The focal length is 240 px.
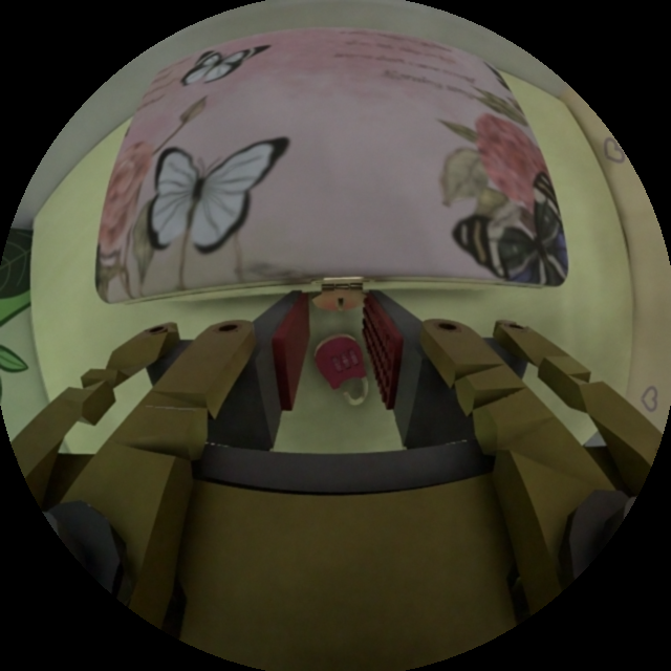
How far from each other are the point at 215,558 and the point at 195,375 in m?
0.022

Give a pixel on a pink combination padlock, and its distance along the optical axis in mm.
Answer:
[330, 364], 150 mm

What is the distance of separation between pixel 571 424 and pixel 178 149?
1.484ft

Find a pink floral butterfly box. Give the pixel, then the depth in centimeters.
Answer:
[376, 181], 7.1 centimeters

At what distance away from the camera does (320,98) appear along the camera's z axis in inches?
2.53

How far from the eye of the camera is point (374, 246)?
7.3 centimetres

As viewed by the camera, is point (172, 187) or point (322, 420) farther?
point (322, 420)

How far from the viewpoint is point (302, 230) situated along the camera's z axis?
0.236 ft

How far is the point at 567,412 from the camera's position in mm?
182

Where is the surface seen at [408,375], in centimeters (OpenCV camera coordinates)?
(1.6, 0.9, 4.9)

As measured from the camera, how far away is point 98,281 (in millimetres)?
70

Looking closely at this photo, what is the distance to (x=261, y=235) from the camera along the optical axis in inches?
2.82

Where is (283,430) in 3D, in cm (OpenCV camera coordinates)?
(-4.0, 7.3, 16.8)

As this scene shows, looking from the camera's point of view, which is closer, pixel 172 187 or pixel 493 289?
pixel 172 187

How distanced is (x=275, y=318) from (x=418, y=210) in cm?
6.2

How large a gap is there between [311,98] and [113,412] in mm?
309

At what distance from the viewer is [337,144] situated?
68mm

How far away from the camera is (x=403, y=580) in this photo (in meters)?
0.009
